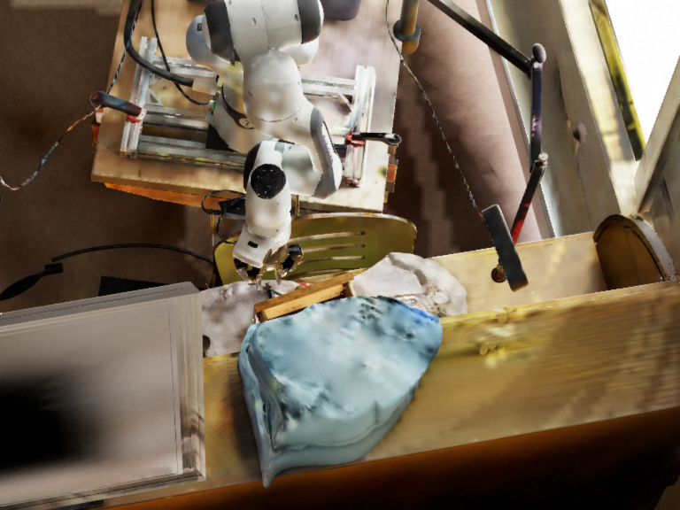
(1) If you stretched a string from the spot at pixel (281, 54) straight to the blue cloth at (370, 351), how long would it be?
Solution: I get 0.56 metres.
(2) What is the distance between the spot at pixel (129, 401) and the spot at pixel (433, 336), measured point to point?
Solution: About 0.75 metres.
(3) The spot at pixel (326, 216) to the spot at pixel (274, 85), how far?
Solution: It comes to 0.61 metres.
